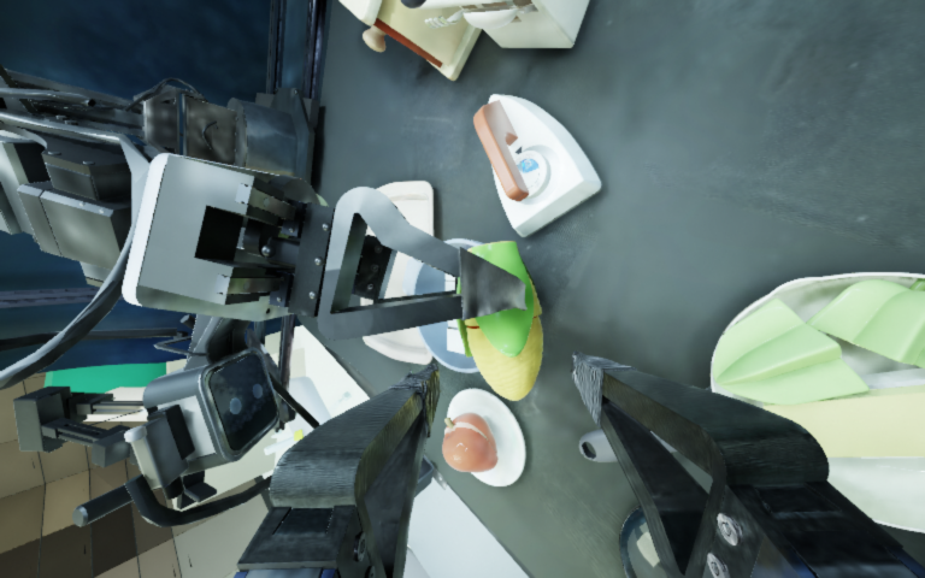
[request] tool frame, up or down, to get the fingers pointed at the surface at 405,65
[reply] up
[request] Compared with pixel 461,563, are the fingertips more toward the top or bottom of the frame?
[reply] top
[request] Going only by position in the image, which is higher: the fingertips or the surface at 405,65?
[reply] the surface at 405,65
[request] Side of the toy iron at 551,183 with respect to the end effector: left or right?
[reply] right
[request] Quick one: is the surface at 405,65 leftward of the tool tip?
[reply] yes
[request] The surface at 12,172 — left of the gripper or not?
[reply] yes
